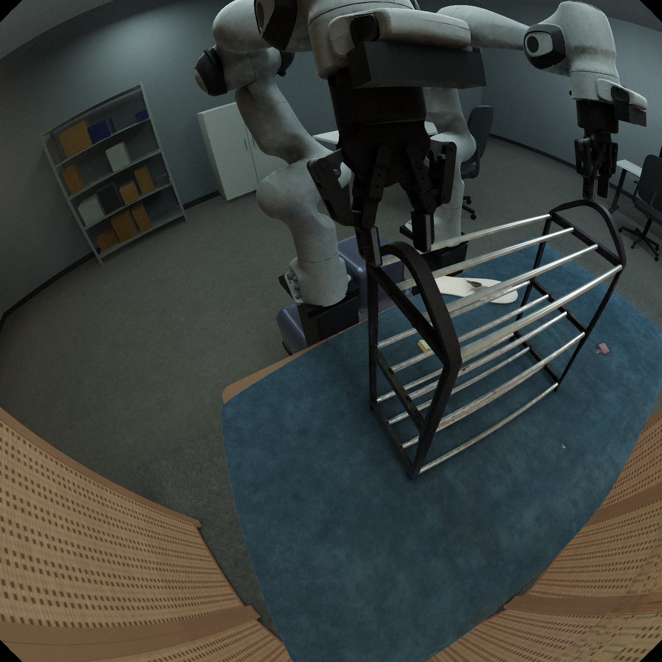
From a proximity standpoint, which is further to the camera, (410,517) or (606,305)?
(606,305)

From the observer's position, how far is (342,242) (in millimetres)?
1056

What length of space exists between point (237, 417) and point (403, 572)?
1.571ft

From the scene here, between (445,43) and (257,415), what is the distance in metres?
0.700

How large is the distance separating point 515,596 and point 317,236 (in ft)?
5.017

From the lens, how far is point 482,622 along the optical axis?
2.291 feet

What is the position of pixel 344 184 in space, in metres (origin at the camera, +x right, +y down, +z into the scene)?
(0.033, -0.352, 0.695)

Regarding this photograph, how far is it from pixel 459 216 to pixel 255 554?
109.0cm

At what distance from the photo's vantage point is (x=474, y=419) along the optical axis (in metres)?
0.603

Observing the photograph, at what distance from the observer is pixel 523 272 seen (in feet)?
2.977

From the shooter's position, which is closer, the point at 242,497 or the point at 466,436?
the point at 242,497

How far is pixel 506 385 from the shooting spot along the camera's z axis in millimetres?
430

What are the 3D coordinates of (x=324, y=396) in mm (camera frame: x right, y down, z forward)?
(-14, 148, 688)

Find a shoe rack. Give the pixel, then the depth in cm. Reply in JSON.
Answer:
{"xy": [443, 348], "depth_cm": 27.6}

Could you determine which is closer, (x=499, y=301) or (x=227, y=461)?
(x=227, y=461)

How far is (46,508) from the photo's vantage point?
37.9 centimetres

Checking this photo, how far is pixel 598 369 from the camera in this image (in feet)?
2.039

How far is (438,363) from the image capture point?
2.340 ft
